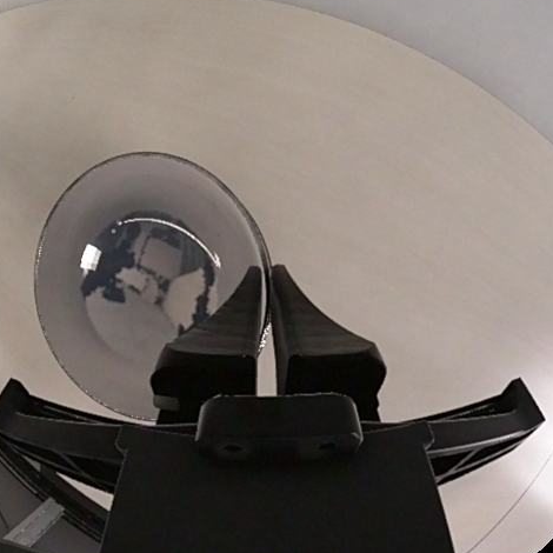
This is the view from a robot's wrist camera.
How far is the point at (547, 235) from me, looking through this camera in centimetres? 23.1
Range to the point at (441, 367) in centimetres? 24.2
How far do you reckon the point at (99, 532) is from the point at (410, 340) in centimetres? 55.1
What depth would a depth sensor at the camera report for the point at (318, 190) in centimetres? 23.7
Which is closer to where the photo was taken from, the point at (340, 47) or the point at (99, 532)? point at (340, 47)
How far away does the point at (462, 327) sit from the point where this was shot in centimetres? 24.0
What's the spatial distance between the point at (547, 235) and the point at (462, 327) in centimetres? 16.6
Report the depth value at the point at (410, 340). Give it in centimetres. 24.2
